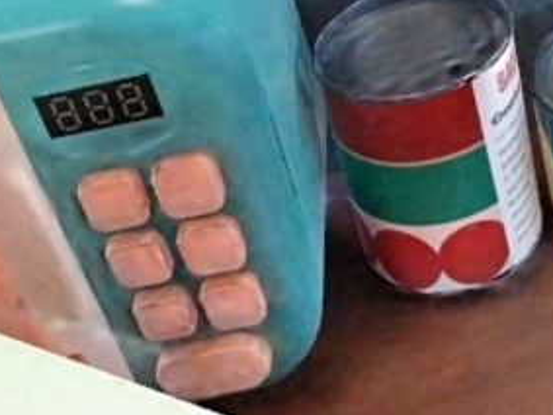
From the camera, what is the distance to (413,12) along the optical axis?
0.411 m

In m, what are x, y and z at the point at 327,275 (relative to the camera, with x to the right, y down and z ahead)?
(0.018, 0.023, 0.440)

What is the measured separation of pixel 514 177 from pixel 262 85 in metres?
0.102

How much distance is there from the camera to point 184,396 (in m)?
0.393

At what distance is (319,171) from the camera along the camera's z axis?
41.0 cm

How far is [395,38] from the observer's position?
1.320 ft

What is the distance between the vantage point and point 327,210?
1.528 feet

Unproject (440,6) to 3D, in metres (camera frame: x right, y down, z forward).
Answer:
(0.054, -0.066, 0.409)

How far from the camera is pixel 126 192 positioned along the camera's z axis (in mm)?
342

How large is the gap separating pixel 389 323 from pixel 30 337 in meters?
0.117

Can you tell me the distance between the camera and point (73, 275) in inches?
14.53

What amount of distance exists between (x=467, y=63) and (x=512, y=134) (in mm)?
28

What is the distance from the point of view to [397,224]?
0.402 meters

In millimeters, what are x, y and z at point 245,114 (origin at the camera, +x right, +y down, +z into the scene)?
(-8, -25, 334)

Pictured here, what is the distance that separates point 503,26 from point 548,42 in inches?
1.21

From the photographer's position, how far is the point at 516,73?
38.9 centimetres
